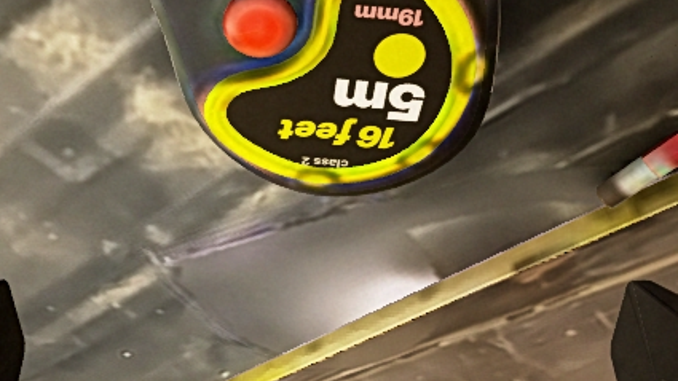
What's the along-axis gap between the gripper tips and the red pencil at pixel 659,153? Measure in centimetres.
10.1cm
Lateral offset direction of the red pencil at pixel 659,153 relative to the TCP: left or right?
right
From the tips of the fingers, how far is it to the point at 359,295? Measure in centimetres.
15.5cm
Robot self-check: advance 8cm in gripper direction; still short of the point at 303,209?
yes
